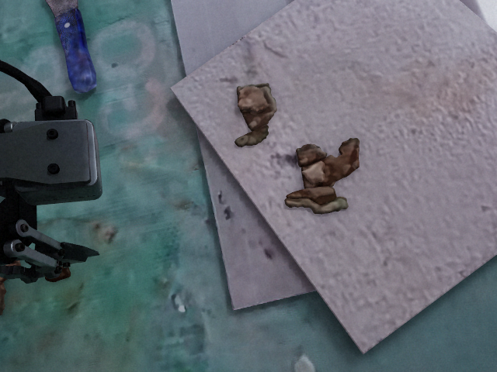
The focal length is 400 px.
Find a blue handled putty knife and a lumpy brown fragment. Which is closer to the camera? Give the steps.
Blue handled putty knife: at (77, 43), depth ≈ 44.6 cm
Lumpy brown fragment: at (250, 96), depth ≈ 38.0 cm
Depths: 38.0 < 44.6
Closer: lumpy brown fragment
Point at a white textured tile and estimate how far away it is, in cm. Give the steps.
Pixel: (400, 117)
Edges: (291, 2), (482, 265)
Apparent size = √((482 − 291)² + (265 − 2)²) = 325 px
Physical size ≈ 29.9 cm
Distance = focal length × physical size / apparent size = 400 × 29.9 / 325 = 36.8 cm
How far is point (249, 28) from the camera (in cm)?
42.0
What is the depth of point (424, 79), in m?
0.363
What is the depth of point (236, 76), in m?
0.399
